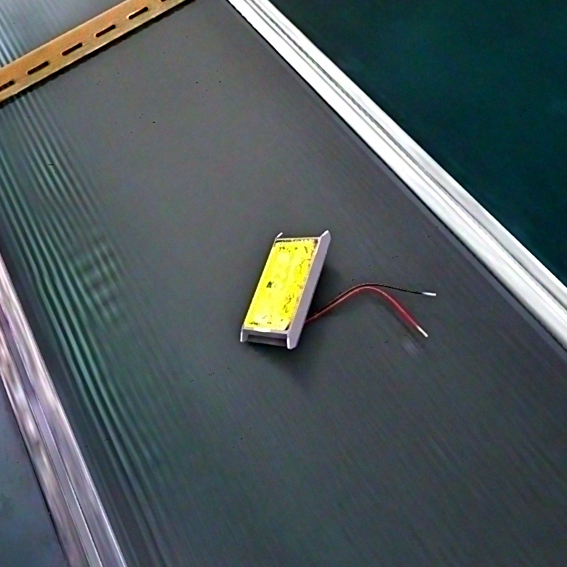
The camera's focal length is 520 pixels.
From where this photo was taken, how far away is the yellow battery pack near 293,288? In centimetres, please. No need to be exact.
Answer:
46
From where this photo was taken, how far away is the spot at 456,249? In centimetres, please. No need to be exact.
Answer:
50
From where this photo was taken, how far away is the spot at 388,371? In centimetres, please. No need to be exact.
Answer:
46
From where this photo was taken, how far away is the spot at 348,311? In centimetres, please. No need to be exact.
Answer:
49
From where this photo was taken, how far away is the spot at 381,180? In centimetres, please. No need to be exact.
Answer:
54
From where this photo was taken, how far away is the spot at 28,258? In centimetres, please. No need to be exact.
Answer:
54
